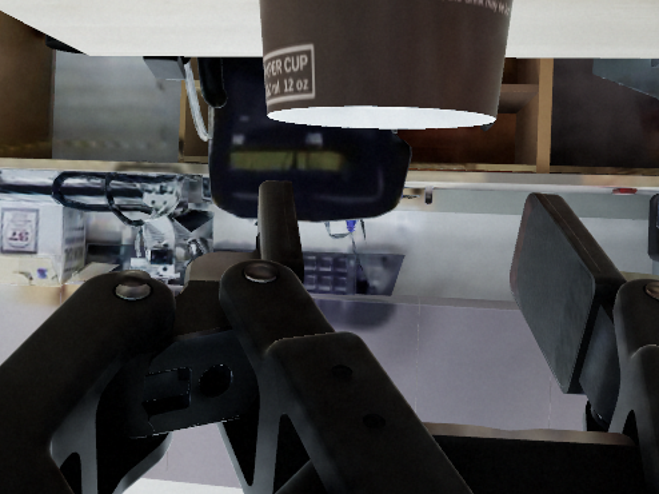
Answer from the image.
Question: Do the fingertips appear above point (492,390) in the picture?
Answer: yes

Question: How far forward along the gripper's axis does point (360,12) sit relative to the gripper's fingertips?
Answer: 4.8 centimetres

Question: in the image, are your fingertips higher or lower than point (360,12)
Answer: lower

